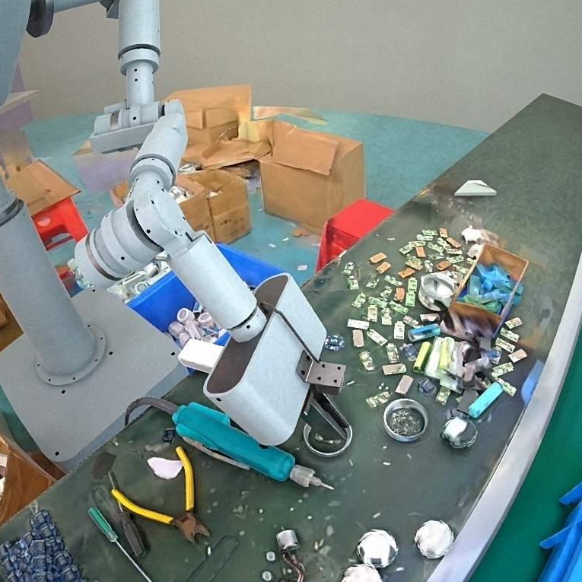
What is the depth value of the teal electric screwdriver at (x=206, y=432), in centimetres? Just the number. 45.2
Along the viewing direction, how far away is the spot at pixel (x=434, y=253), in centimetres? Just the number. 74.1
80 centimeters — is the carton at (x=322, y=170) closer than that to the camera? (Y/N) N
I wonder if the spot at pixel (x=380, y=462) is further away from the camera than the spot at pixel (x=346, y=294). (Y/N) N
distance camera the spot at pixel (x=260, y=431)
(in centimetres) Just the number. 34.1
